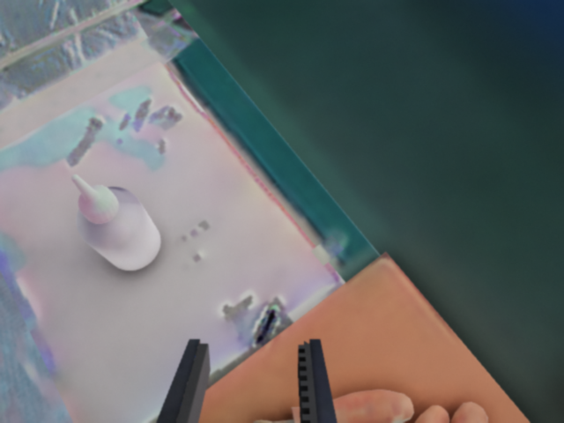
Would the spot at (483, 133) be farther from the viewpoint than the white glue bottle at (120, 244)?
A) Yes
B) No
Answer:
A
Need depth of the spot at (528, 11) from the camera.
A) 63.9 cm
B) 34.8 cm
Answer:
B
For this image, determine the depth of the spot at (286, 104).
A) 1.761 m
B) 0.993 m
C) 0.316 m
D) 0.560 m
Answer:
C
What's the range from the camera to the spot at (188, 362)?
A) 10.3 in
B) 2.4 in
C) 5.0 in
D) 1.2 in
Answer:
C
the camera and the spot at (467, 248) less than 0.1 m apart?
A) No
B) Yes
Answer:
A
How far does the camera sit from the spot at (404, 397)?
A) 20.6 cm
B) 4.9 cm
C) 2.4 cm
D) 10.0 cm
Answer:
A
